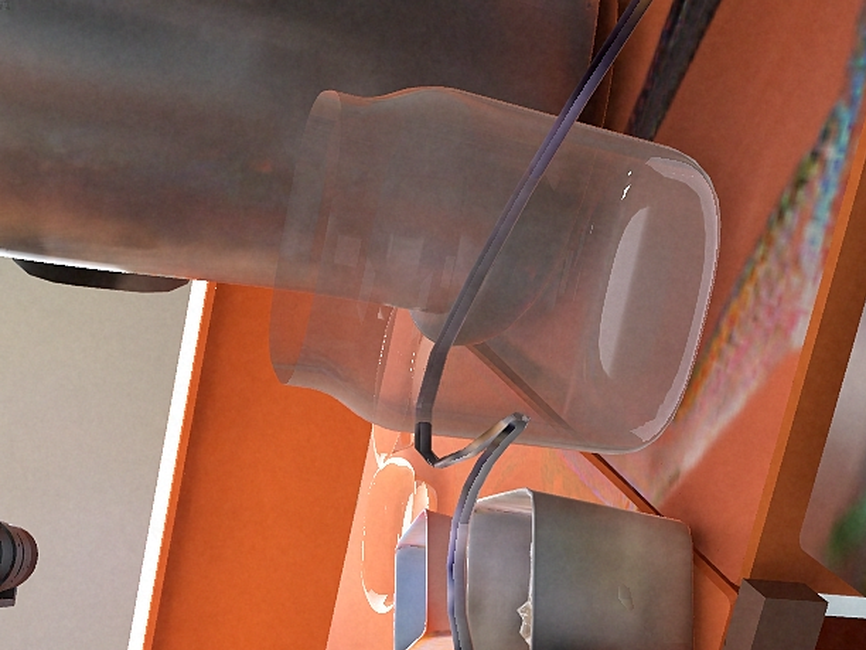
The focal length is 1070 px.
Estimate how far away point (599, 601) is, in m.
0.450
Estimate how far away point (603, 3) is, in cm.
63.8
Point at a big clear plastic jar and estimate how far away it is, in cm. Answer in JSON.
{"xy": [409, 327], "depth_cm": 44.9}
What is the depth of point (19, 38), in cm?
51.9
